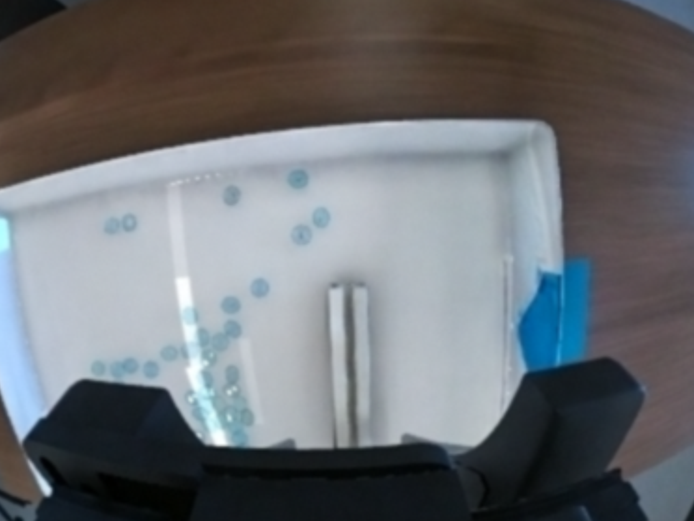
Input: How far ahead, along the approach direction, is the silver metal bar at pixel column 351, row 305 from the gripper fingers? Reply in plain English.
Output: The approach depth from the fingertips to the silver metal bar at pixel column 351, row 305 is about 6.1 centimeters.
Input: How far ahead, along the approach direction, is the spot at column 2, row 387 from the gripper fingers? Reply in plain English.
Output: The approach depth from the fingertips to the spot at column 2, row 387 is about 2.9 centimeters.
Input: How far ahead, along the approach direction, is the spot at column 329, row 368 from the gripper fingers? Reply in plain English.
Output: The approach depth from the fingertips to the spot at column 329, row 368 is about 6.6 centimeters.
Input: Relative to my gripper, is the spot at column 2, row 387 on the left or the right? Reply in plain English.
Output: With respect to the fingers, the spot at column 2, row 387 is located on the left.
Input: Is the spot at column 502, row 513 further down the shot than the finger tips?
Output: Yes.
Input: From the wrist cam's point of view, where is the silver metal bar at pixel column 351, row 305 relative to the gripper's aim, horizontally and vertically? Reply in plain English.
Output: The sideways and vertical offset from the gripper's axis to the silver metal bar at pixel column 351, row 305 is 0.4 centimeters to the right and 3.8 centimeters up.
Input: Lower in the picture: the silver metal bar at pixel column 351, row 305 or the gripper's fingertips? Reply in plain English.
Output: The gripper's fingertips are lower in the picture.
